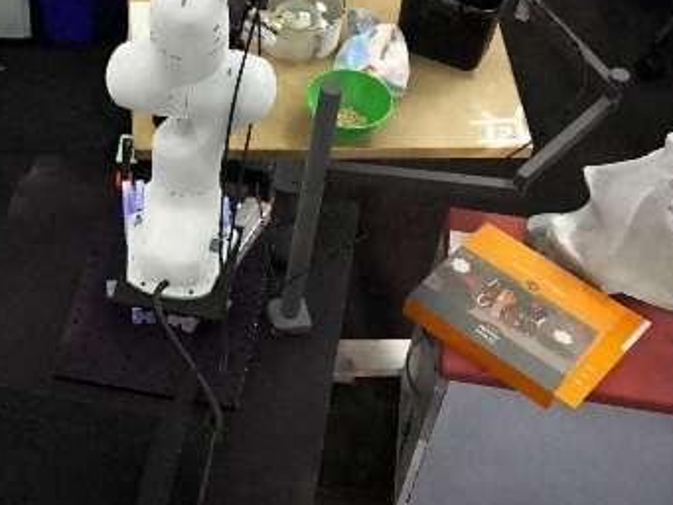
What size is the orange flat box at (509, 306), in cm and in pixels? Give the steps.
True size ≈ 35.3 cm
Opposite edges: (442, 262), (607, 372)
Size in the image = √((607 − 442)² + (372 − 262)²) = 198 px
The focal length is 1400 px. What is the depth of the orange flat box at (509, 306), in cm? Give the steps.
Depth = focal length × true size / size in the image = 1400 × 35.3 / 198 = 249.6 cm
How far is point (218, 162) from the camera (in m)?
2.22
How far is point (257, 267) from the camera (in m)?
2.39
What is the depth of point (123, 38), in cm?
384.8
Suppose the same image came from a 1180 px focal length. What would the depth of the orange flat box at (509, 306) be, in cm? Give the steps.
Depth = focal length × true size / size in the image = 1180 × 35.3 / 198 = 210.4 cm
